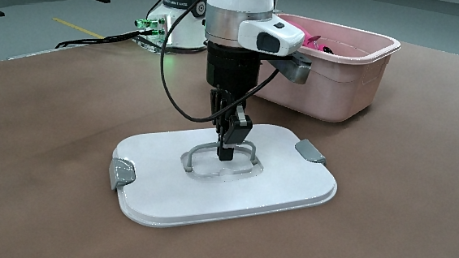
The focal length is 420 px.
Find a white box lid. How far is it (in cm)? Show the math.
Location: (150, 178)
Endpoints: (110, 184), (324, 166)
Size in pixels = sqrt((324 - 110)^2 + (184 - 166)^2) = 215 px
True size ≈ 33.4 cm
Distance from the camera = focal length * true size / size in pixels = 420 * 33.4 / 215 = 65.2 cm
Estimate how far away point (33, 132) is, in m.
0.752
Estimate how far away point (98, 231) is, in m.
0.538
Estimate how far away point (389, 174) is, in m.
0.698
